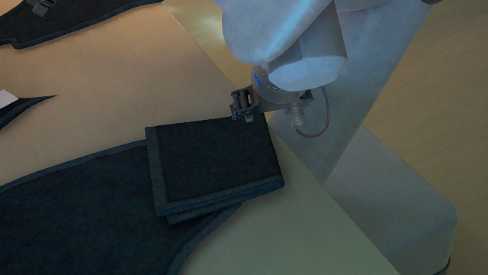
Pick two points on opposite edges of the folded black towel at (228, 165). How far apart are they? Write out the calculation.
Real span ≈ 15.1 cm
Edges: (151, 176), (277, 159)
Span in pixels = √((277 - 151)² + (176 - 159)²) = 127 px
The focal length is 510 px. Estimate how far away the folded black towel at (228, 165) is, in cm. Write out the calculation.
Depth = focal length · real span / span in pixels = 510 · 15.1 / 127 = 60.6 cm
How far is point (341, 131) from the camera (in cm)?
101.0
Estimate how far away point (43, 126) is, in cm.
74.1
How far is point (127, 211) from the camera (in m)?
0.58
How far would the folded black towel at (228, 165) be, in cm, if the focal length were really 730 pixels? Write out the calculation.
Depth = focal length · real span / span in pixels = 730 · 15.1 / 127 = 86.8 cm
